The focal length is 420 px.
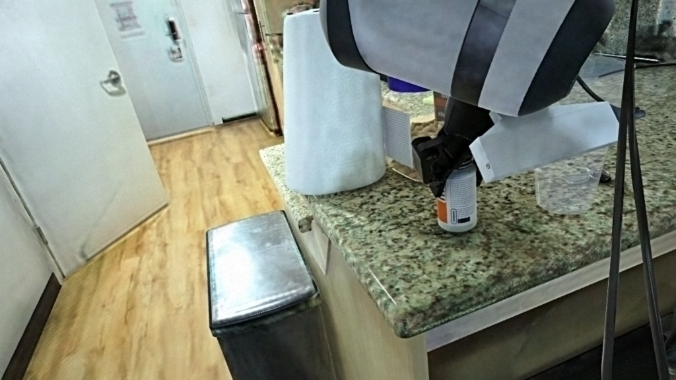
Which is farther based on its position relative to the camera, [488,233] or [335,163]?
[335,163]

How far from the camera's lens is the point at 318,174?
2.262ft

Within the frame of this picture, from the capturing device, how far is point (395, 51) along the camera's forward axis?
0.891ft

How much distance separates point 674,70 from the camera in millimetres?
1035

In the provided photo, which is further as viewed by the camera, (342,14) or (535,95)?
(342,14)

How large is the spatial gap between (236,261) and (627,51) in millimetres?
1028

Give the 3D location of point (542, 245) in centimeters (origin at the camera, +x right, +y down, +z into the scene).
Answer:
(24.5, 6.7, 50.2)

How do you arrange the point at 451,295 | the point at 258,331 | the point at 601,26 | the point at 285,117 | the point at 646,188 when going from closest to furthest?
the point at 601,26 → the point at 451,295 → the point at 646,188 → the point at 285,117 → the point at 258,331

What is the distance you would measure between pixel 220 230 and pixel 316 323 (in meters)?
0.47

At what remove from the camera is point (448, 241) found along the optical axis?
0.54m

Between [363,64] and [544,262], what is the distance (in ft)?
1.09

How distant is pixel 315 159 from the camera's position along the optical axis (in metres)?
0.68

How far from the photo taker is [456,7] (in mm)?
243

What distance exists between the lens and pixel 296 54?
636 mm

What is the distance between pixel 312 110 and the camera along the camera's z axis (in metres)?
0.65

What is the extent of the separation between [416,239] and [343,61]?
30.9 centimetres

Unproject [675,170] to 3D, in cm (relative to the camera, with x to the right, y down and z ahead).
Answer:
(49.2, -2.8, 61.2)
